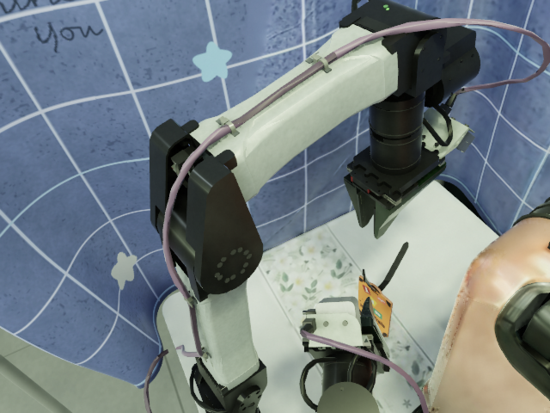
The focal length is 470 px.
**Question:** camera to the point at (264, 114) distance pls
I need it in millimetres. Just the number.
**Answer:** 366

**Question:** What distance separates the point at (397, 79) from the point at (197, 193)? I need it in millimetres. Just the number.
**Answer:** 207

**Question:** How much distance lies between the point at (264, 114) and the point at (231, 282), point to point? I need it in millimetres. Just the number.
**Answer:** 146

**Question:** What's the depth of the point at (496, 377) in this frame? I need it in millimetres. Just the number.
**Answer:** 401

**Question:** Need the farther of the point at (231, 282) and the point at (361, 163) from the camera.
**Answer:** point at (361, 163)

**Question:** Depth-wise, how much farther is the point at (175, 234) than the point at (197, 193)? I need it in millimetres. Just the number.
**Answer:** 58

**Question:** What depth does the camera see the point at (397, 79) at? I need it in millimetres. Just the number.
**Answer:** 412

